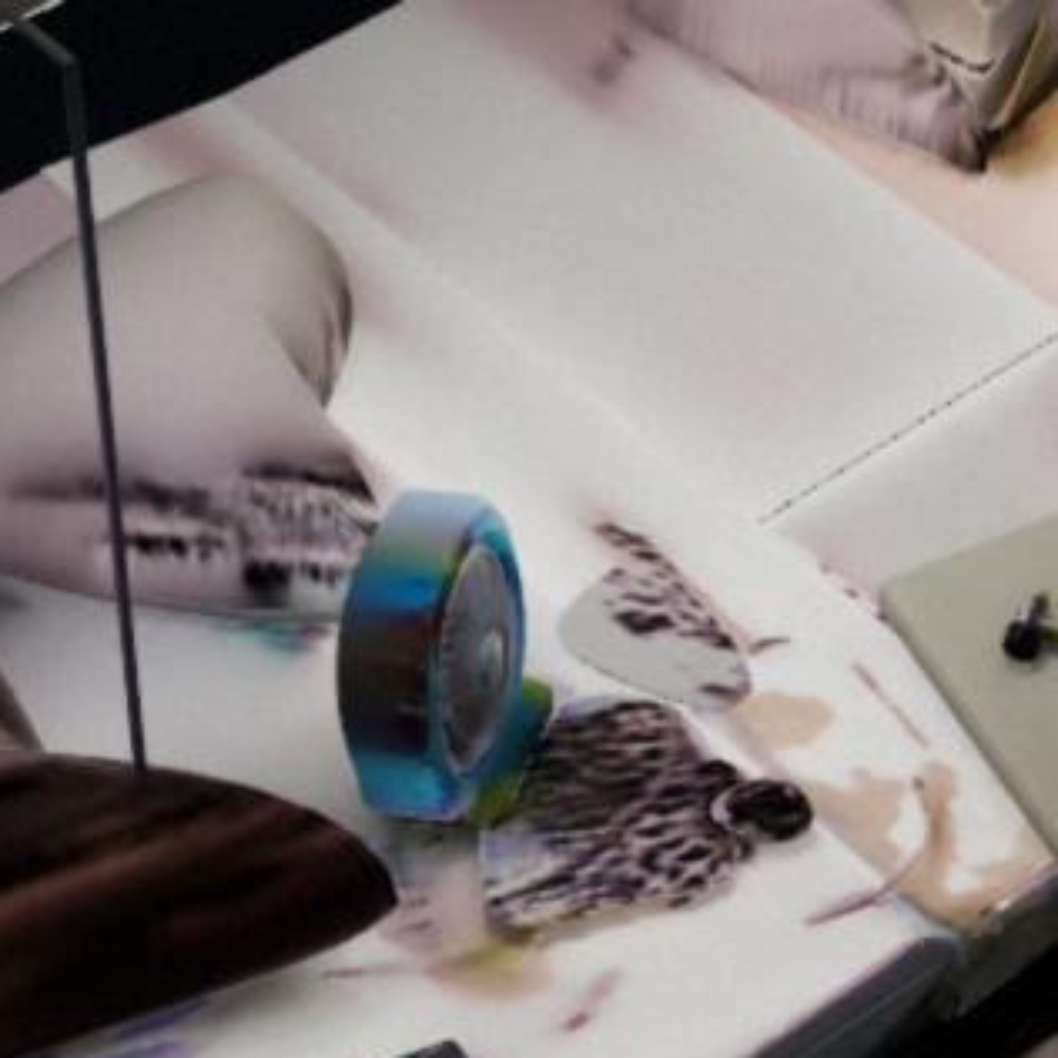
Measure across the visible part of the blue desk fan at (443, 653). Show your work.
True size ≈ 28.4 cm
Edges: (443, 493), (443, 826)
Size in the image = 826 - 493 = 333 px
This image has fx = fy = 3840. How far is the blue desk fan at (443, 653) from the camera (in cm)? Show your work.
Distance from the camera = focal length × true size / size in the image = 3840 × 28.4 / 333 = 327.5 cm
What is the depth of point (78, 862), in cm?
302.1
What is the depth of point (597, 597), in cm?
351.7
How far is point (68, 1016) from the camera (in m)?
3.094
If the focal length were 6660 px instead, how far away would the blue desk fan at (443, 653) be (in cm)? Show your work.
Distance from the camera = focal length × true size / size in the image = 6660 × 28.4 / 333 = 568.0 cm
